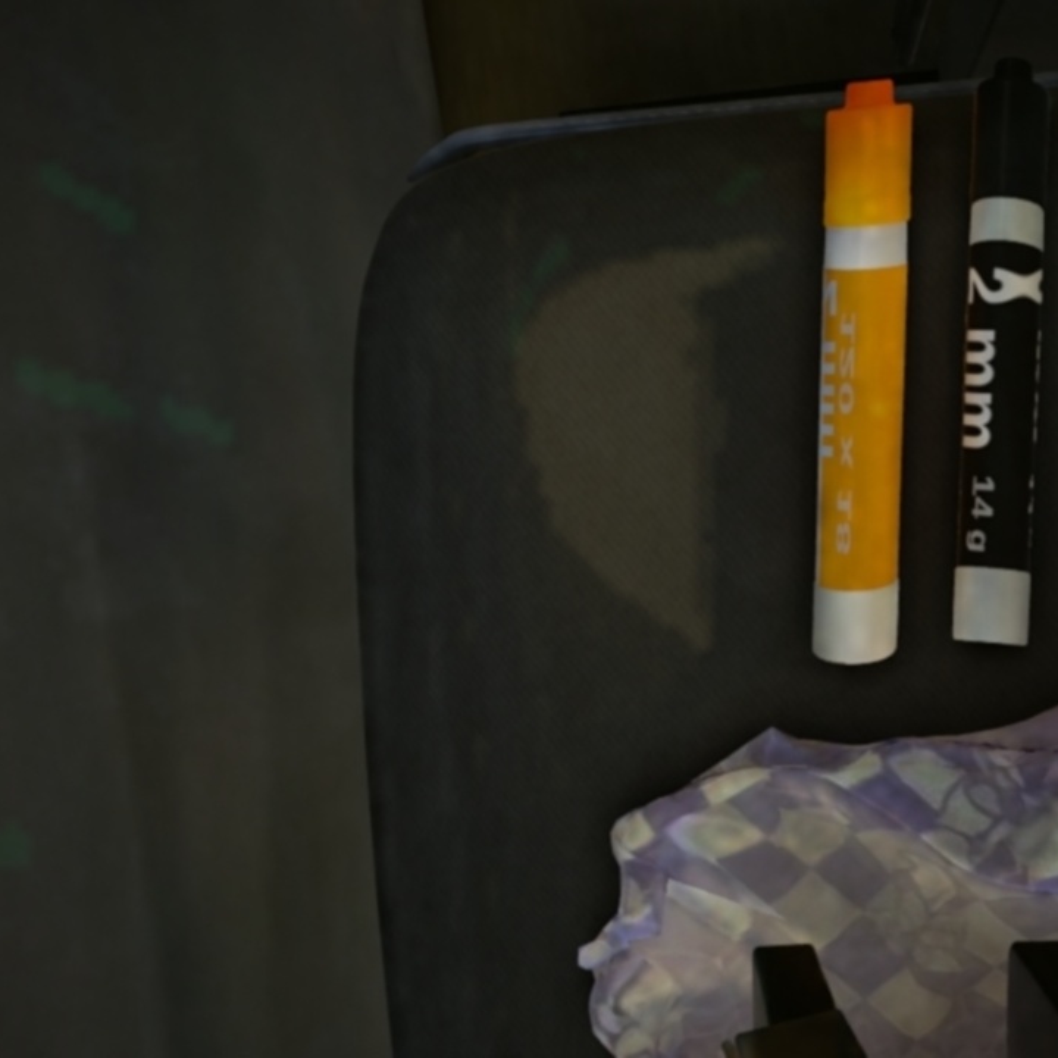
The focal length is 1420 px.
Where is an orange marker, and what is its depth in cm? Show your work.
Pixel: (860, 492)
Endpoints: (854, 664), (866, 226)
Apparent span = √((866 - 854)² + (664 - 226)²) = 438 px
Actual span ≈ 9.4 cm
Distance = focal length · actual span / apparent span = 1420 · 9.4 / 438 = 30.5 cm
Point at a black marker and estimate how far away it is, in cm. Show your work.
Pixel: (999, 180)
Endpoints: (989, 641), (1013, 57)
Apparent span = √((1013 - 989)² + (641 - 57)²) = 584 px
Actual span ≈ 12.3 cm
Distance = focal length · actual span / apparent span = 1420 · 12.3 / 584 = 29.9 cm
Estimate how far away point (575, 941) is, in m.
0.341
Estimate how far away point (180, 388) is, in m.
0.545
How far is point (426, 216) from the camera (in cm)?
33.5
